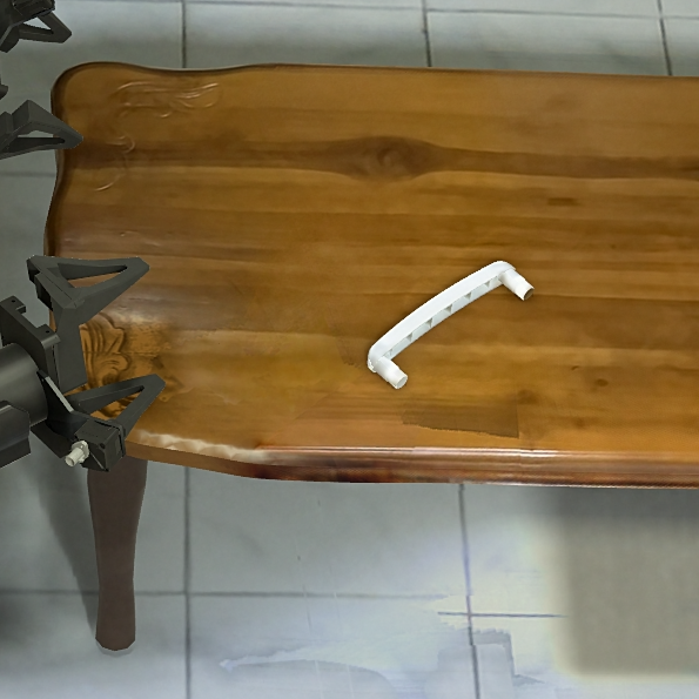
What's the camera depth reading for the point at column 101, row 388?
2.06 m
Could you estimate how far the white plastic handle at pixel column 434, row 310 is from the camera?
2.79 m
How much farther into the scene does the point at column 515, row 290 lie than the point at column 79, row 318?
0.88 m
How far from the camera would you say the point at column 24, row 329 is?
1.95 m
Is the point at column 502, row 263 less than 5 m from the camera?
yes
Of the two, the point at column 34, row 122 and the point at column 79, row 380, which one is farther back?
the point at column 34, row 122
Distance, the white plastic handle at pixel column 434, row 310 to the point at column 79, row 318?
0.88 m
